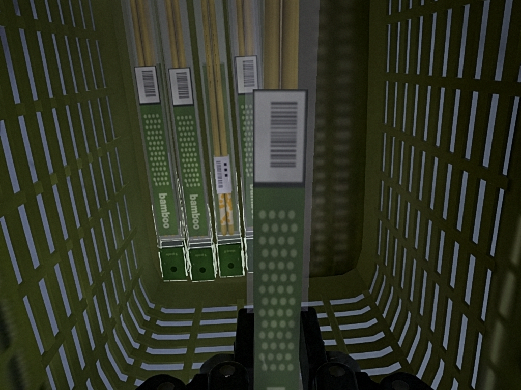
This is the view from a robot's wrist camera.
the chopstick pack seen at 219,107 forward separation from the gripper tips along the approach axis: 23.1 cm
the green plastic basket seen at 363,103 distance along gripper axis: 25.5 cm
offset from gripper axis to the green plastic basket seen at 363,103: right by 9.0 cm, then up by 7.1 cm
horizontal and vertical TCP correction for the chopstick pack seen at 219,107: left by 4.3 cm, then up by 6.9 cm
